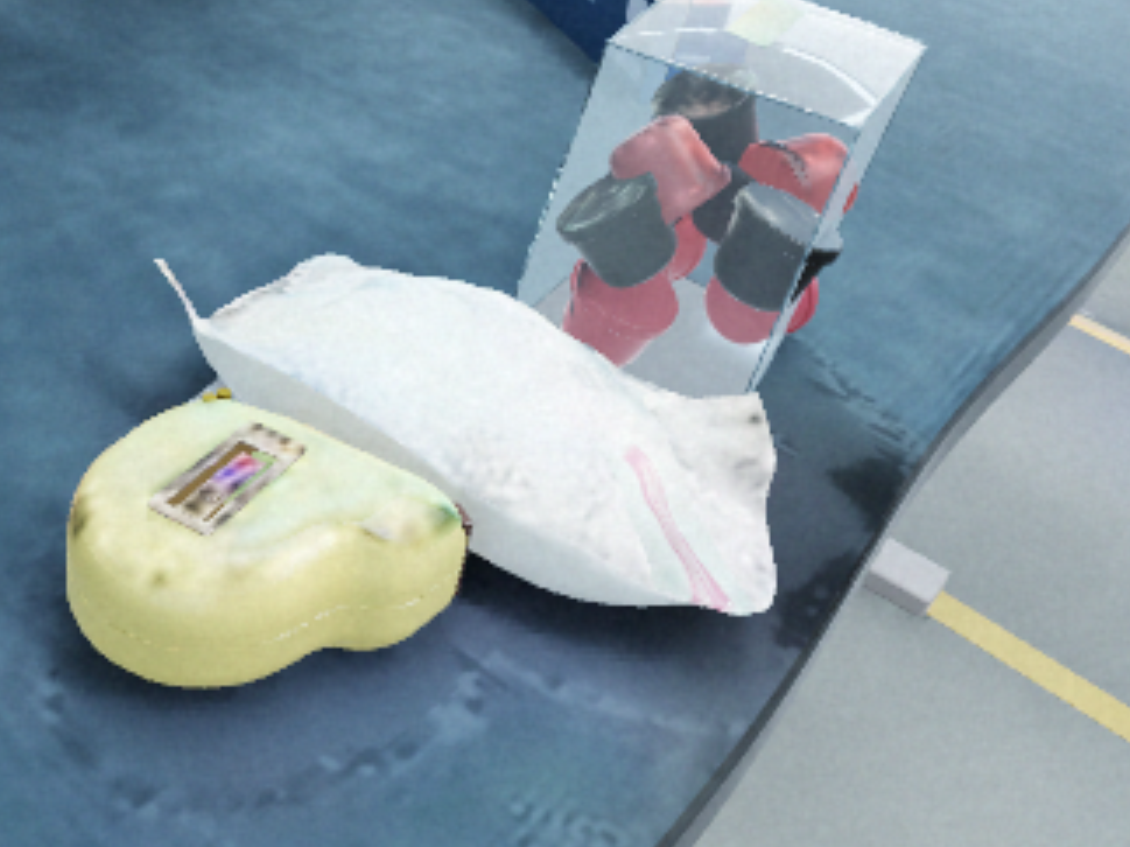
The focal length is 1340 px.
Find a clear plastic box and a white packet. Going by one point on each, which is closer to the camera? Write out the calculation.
Clear plastic box: pixel (634, 246), depth: about 39.5 cm
White packet: pixel (495, 414), depth: about 34.6 cm
Comparison: 34.6 < 39.5
Closer: white packet
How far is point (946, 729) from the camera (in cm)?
137.5
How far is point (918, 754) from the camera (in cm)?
134.0
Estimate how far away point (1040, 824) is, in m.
1.299
